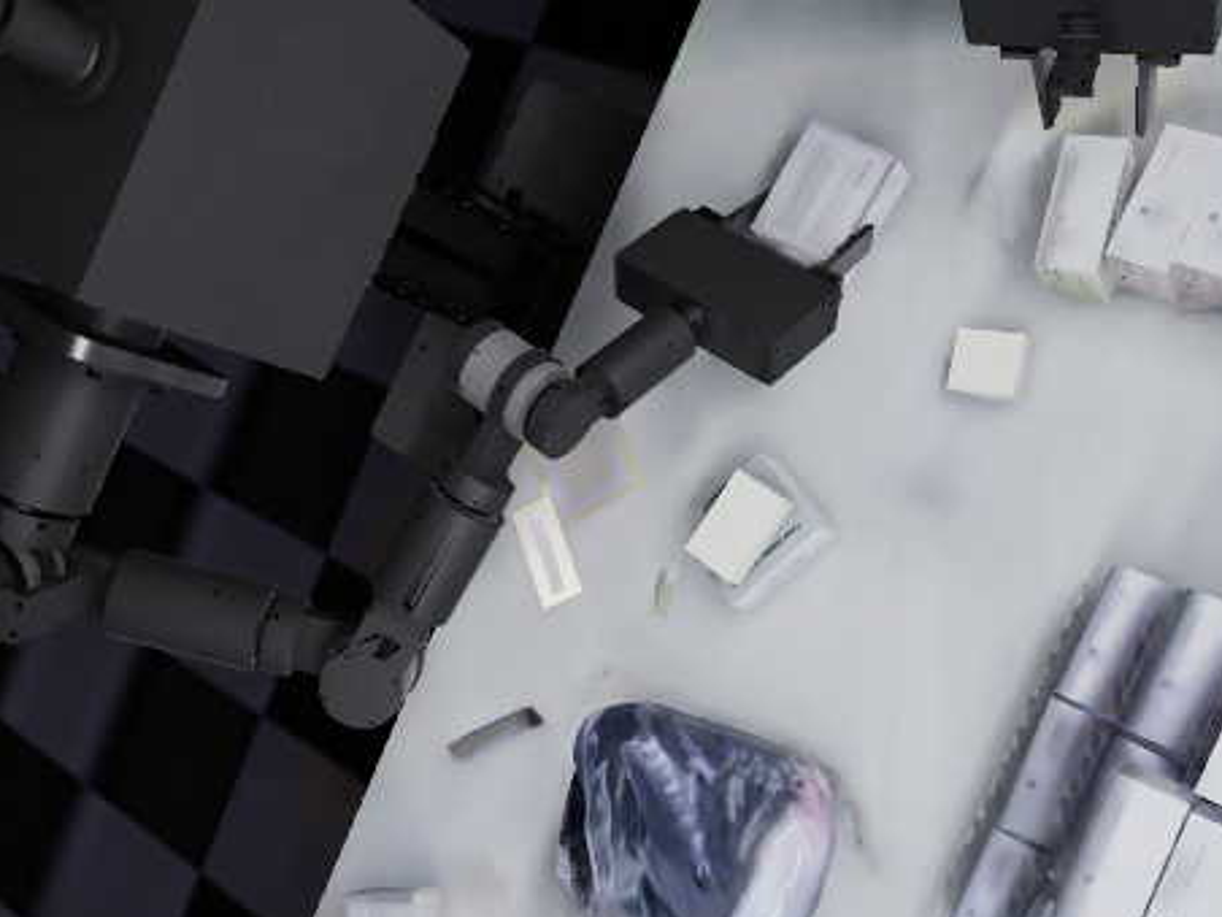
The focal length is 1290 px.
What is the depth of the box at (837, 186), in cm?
98.9
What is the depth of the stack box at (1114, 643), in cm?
87.8
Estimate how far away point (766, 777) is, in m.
1.018
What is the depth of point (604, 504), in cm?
116.6
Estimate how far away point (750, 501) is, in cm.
102.9
